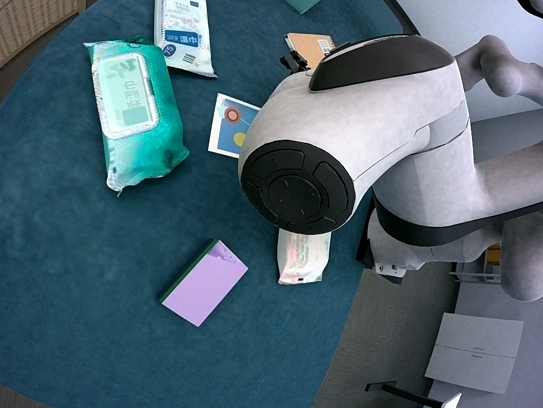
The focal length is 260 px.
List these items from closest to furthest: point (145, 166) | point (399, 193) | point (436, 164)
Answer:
1. point (436, 164)
2. point (399, 193)
3. point (145, 166)

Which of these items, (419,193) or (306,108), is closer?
(306,108)

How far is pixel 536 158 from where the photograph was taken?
0.137 metres

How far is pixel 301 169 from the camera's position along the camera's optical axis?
0.438 feet

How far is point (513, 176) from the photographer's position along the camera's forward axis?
14.8 centimetres

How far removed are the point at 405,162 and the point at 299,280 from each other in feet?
1.003

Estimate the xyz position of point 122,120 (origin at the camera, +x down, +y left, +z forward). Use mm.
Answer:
(-89, 160, 240)

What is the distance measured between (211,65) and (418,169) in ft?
1.082

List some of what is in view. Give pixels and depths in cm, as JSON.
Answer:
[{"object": "green wet wipes pack", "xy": [135, 138], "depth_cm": 25.2}]

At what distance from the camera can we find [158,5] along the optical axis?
28.2 cm

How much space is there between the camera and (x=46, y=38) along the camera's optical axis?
2.247 ft

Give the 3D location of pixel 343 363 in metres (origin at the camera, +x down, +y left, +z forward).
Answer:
(1.144, -0.516, 1.594)

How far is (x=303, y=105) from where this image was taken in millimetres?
148

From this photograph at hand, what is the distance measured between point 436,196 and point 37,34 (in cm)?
139.9

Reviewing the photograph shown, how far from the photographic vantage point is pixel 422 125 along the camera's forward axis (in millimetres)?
131

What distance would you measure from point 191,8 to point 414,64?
0.358m

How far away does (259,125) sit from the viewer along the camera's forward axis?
0.507 feet

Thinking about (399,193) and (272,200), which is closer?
(272,200)
